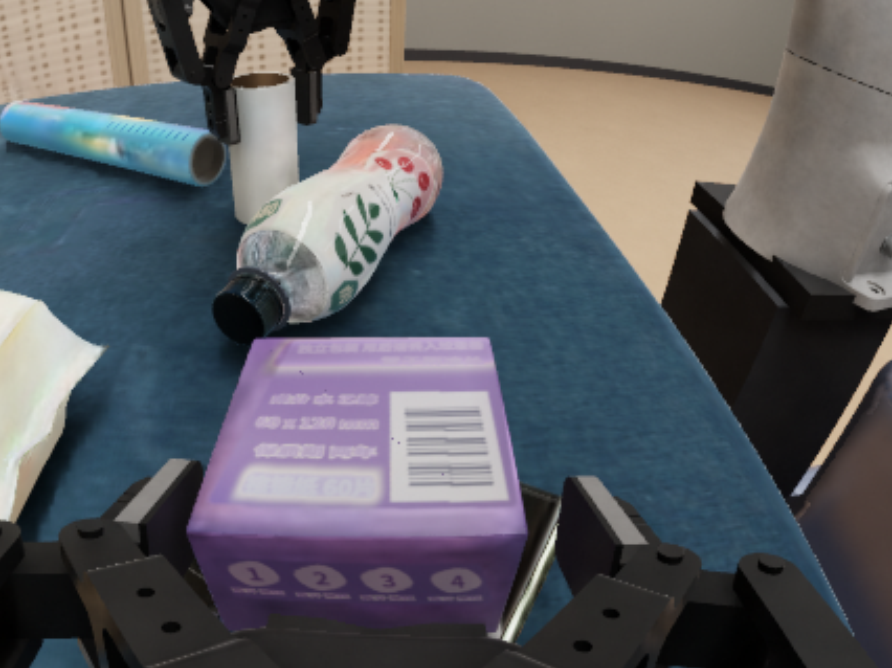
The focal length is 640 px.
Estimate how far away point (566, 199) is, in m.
0.466
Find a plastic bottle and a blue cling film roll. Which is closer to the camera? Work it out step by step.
Plastic bottle: pixel (388, 174), depth: about 36.0 cm
Blue cling film roll: pixel (145, 143), depth: about 46.8 cm
Comparison: 36.0 < 46.8
Closer: plastic bottle
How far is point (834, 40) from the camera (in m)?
0.289
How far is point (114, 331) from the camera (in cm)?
33.2
